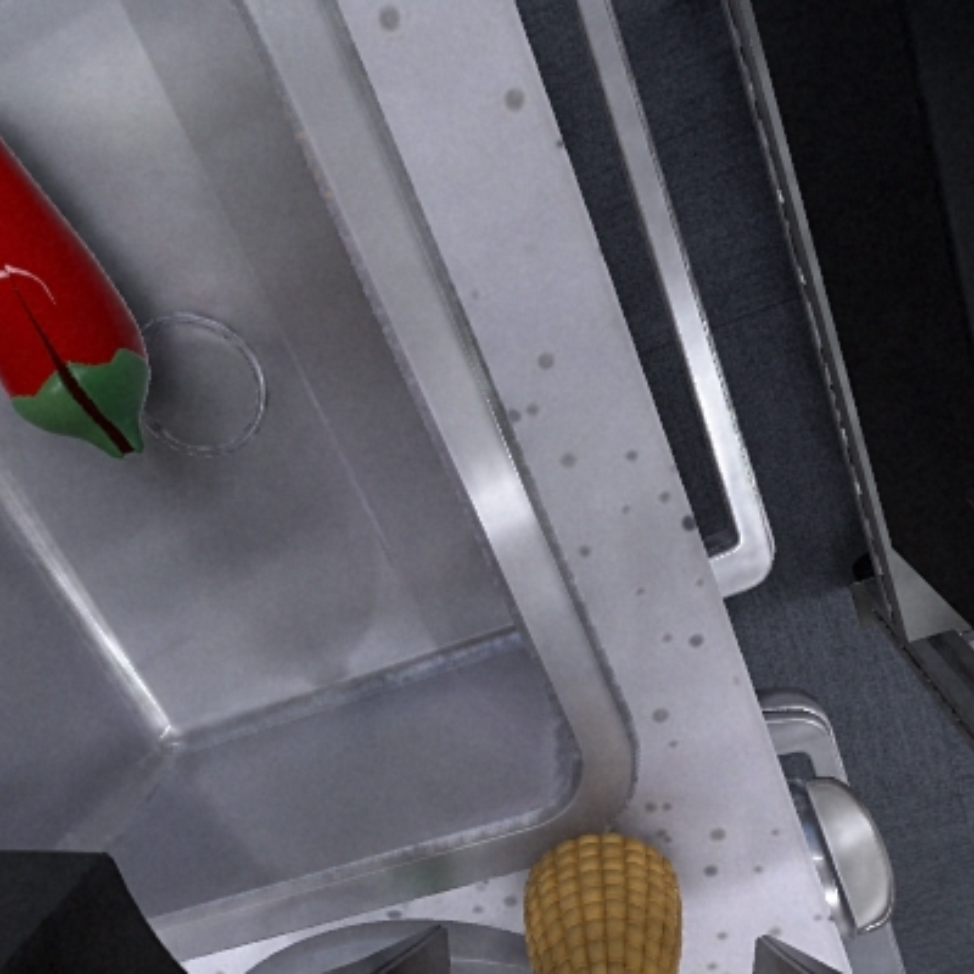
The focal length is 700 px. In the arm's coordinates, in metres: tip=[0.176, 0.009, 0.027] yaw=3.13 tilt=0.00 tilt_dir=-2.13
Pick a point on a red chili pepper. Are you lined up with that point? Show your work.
Red chili pepper: at (32, 300)
Going straight down, the gripper lands at: (600, 881)
Gap right in the picture ≈ -0.127 m
Gap up in the picture ≈ 0.125 m
Picture right, in the arm's axes = (cos(yaw), sin(yaw)) = (cos(3.13), sin(3.13)) = (-1.000, 0.012)
Picture up, in the arm's axes = (-sin(yaw), cos(yaw)) = (-0.012, -1.000)
Move = gap right * picture right + gap up * picture up = -0.127 * (-1.000, 0.012) + 0.125 * (-0.012, -1.000) = (0.126, -0.127) m
New position = tip + move = (0.176, 0.009) + (0.126, -0.127) = (0.302, -0.118) m
Length of the move = sqrt(0.126^2 + (-0.127)^2) = 0.179 m
Lined up (within 0.02 m)? 0.179 >= 0.02, so no
